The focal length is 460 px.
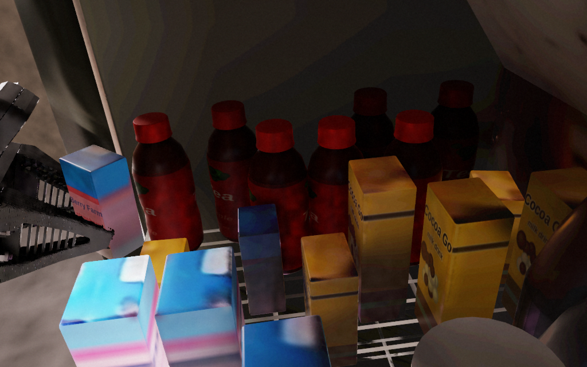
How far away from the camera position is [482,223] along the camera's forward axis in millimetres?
267

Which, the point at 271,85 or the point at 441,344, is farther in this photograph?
the point at 271,85

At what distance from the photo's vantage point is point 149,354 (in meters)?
0.235

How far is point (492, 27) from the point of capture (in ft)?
1.271

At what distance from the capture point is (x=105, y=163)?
326 mm

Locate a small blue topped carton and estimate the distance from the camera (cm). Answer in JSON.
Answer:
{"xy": [253, 218], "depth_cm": 35.0}

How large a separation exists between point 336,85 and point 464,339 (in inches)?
13.93

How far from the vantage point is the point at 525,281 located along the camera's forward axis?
0.207 m

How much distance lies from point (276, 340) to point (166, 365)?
99mm

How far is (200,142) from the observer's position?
44.7cm

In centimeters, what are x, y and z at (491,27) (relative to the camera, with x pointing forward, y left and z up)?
(39.1, -16.7, 13.1)

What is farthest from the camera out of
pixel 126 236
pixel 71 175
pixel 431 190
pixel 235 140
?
pixel 235 140

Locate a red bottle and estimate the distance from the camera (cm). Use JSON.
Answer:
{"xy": [168, 190], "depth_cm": 39.9}

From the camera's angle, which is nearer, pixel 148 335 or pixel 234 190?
pixel 148 335

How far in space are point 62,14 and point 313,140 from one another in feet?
0.898

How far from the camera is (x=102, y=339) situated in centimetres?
22.5

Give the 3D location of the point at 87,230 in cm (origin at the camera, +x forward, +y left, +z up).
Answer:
(33.2, 14.7, -3.3)

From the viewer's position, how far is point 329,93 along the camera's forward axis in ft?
1.420

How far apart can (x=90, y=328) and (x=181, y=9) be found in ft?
0.882
